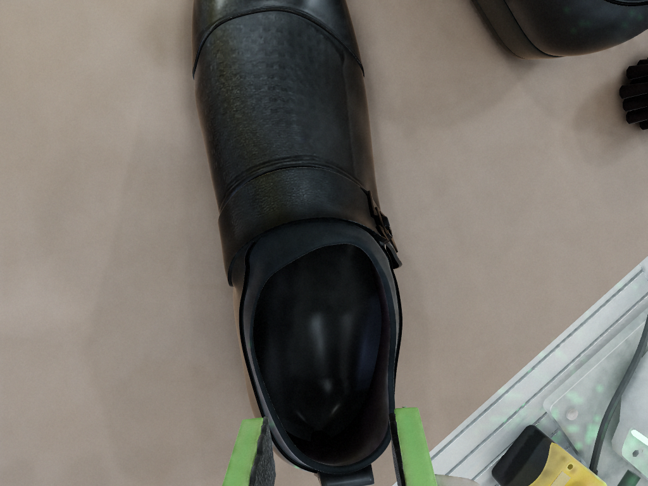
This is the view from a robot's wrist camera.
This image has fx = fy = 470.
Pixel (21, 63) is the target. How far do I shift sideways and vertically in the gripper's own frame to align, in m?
0.147m left; 0.124m up.
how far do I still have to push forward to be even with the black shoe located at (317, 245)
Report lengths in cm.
2.9cm.
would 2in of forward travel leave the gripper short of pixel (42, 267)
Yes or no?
Yes.
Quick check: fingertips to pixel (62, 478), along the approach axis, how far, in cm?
8.6cm.
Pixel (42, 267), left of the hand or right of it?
Left.
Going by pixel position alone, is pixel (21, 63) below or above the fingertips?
Above.
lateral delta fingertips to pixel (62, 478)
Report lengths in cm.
15.1cm left.
